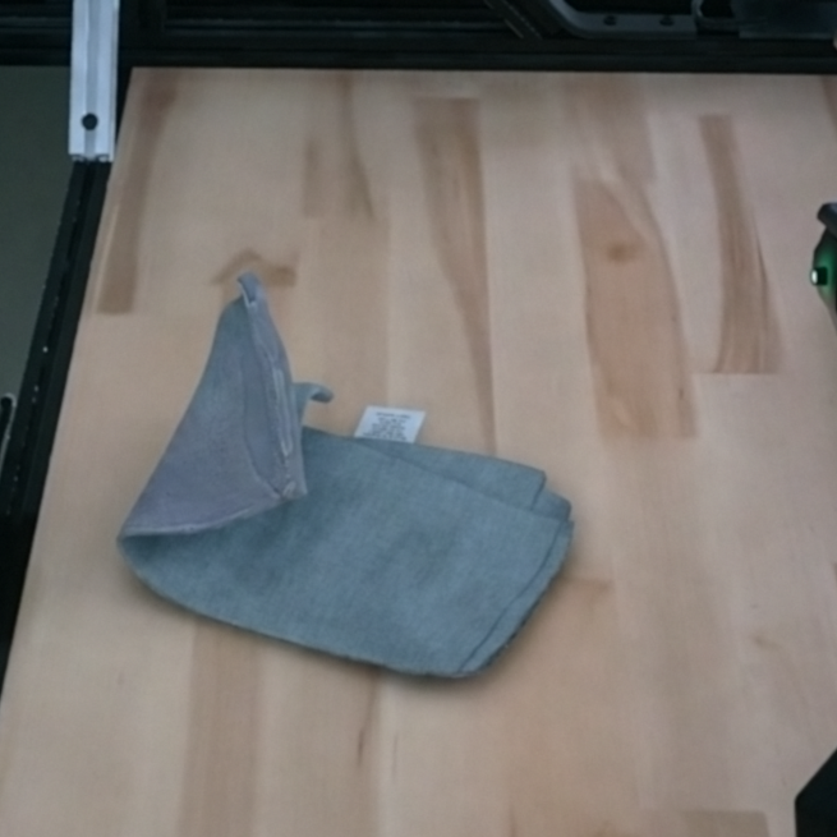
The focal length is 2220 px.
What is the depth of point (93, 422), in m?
0.950
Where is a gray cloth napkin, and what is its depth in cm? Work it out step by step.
Pixel: (229, 478)
Edge pixels: (182, 417), (511, 641)
Size in the image = sqrt((511 - 182)**2 + (641 - 417)**2) = 398 px
Actual size ~ 16.1 cm
Depth = focal length * actual size / size in the image = 2220 * 16.1 / 398 = 89.8 cm
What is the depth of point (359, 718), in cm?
80.7
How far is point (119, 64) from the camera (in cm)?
120.1
